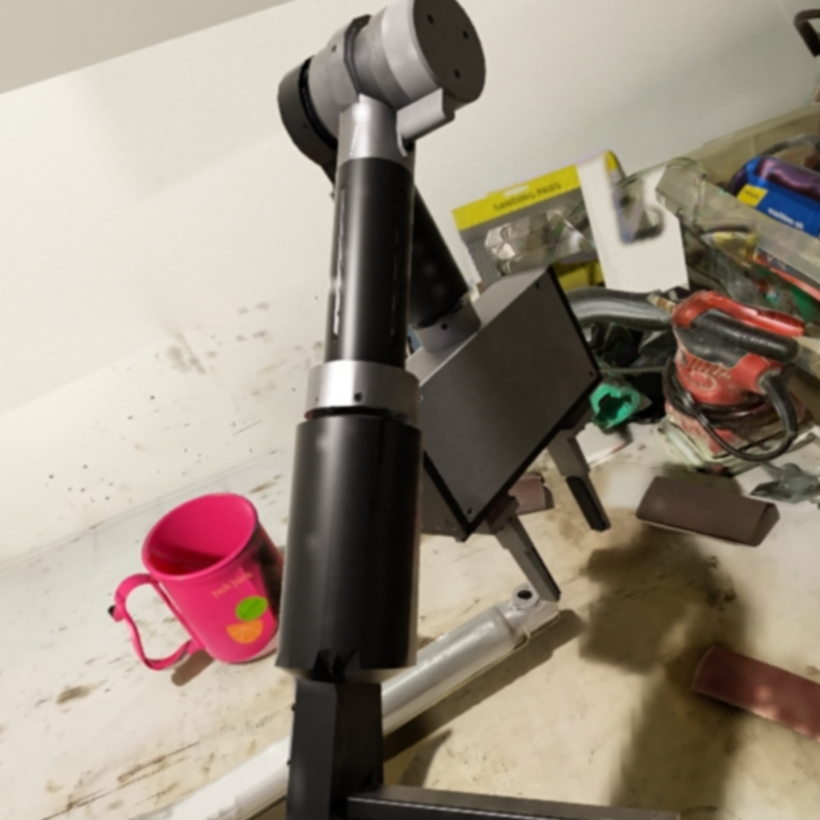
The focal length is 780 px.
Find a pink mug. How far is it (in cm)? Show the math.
Pixel: (218, 547)
Opposite edges: (158, 519), (238, 662)
Apparent span = √((238 - 158)² + (662 - 519)²) = 164 px
Physical span ≈ 13.6 cm
Distance = focal length × physical span / apparent span = 780 × 13.6 / 164 = 64.7 cm
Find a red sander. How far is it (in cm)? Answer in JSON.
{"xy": [718, 410], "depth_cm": 66.2}
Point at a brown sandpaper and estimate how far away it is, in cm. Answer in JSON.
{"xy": [790, 707], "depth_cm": 50.2}
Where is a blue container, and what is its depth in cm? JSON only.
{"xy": [761, 181], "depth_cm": 73.4}
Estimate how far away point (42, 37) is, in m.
0.635
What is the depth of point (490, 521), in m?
0.430
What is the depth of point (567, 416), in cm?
47.5
